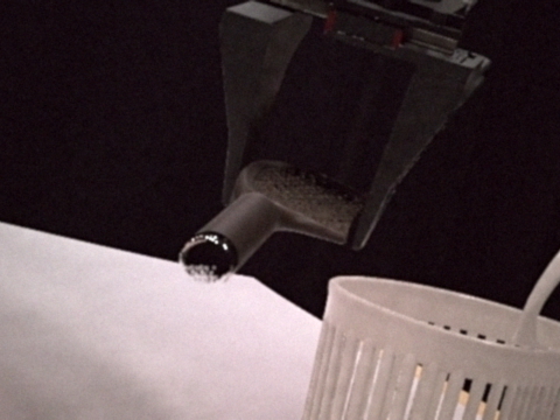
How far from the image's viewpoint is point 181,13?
2.19 m

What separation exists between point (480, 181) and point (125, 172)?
52.9cm

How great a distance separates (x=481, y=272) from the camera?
2517 millimetres

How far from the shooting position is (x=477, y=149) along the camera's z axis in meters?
2.49

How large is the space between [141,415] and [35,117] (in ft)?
4.28

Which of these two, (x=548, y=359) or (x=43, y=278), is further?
(x=43, y=278)

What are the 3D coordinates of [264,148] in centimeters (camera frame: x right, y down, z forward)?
(-1.8, -7.0, 228.7)

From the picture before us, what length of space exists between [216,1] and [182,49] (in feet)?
0.21

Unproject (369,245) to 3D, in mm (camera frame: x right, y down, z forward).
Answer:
(107, 43, 2403)

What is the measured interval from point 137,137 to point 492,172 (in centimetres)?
53.1

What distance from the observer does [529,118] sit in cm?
249.4

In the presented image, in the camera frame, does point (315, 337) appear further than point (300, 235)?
No

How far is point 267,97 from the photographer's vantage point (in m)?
0.84

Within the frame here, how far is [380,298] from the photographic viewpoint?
2.469ft

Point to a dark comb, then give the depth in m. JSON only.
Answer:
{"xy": [316, 207], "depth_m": 0.810}

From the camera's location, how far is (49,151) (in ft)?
7.05

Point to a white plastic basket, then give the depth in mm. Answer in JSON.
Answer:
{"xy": [368, 320], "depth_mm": 667}

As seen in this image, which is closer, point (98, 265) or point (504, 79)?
point (98, 265)

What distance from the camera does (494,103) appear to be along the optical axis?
2488 millimetres
